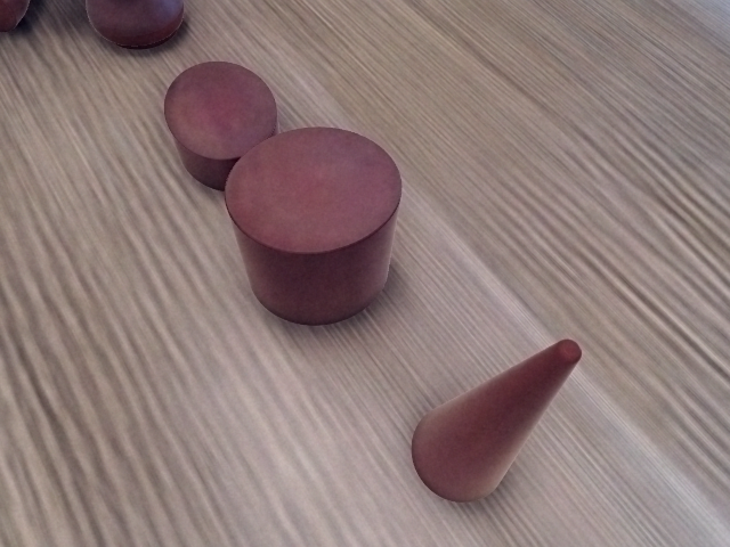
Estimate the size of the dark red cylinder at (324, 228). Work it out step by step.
Real span ≈ 5.2 cm
Endpoints: (294, 129), (351, 316)
Span in the image = √((351 - 294)² + (316 - 129)²) = 195 px
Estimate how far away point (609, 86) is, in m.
0.20
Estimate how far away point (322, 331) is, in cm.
15.3
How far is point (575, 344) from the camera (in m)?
0.07
